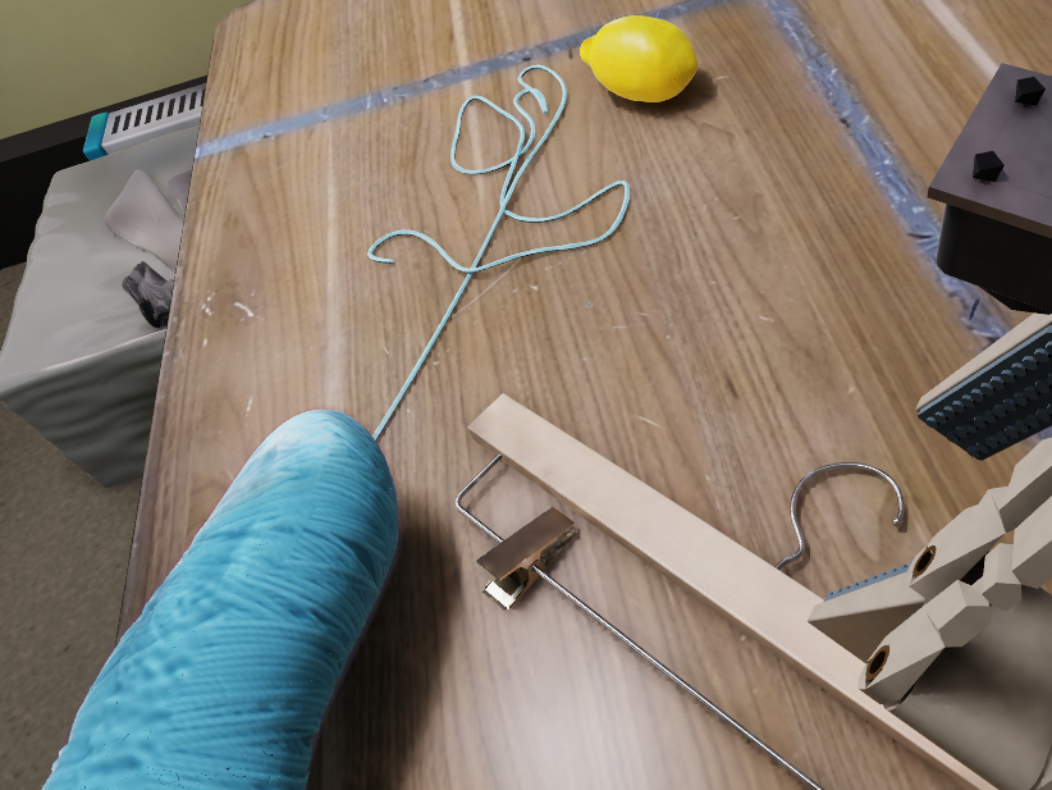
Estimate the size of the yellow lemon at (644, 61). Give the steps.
True span ~ 6.5 cm
Edge pixels: (613, 20), (672, 97)
Apparent span = sqrt((672 - 613)**2 + (97 - 20)**2) = 97 px
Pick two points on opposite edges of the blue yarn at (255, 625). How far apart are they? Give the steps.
True span ~ 8.2 cm
Edge pixels: (155, 582), (350, 666)
Apparent span = sqrt((350 - 155)**2 + (666 - 582)**2) = 212 px
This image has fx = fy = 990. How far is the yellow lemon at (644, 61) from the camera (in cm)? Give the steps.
Depth = focal length * true span / apparent span = 990 * 6.5 / 97 = 66.3 cm
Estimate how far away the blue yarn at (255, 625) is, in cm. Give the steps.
Depth = focal length * true span / apparent span = 990 * 8.2 / 212 = 38.3 cm
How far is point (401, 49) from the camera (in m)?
0.805
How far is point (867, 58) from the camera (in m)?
0.678
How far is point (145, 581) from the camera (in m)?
0.511
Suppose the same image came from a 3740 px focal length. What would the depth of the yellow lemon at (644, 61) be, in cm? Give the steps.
Depth = focal length * true span / apparent span = 3740 * 6.5 / 97 = 250.6 cm
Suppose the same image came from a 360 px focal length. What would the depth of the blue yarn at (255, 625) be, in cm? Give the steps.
Depth = focal length * true span / apparent span = 360 * 8.2 / 212 = 13.9 cm
